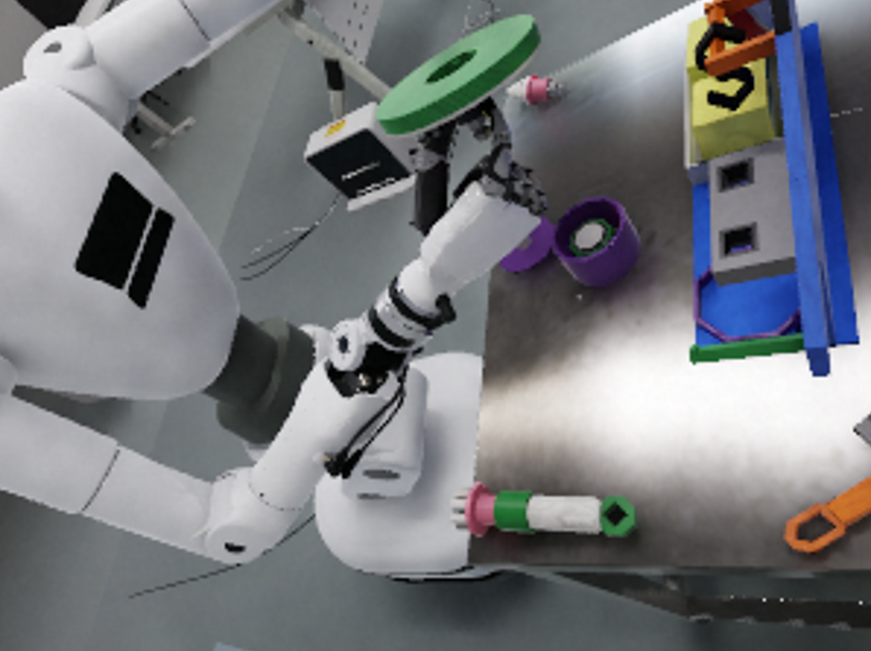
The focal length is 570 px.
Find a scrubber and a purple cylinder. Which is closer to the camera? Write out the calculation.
Scrubber: pixel (524, 515), depth: about 46.8 cm
Purple cylinder: pixel (624, 255), depth: about 52.5 cm
Comparison: 46.8 < 52.5
Answer: scrubber
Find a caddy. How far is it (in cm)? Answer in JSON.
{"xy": [761, 205], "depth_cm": 35.7}
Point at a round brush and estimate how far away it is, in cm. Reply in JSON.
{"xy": [466, 500], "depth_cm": 49.3}
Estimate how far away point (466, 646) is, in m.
1.298
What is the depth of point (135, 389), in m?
0.684
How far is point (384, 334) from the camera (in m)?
0.543
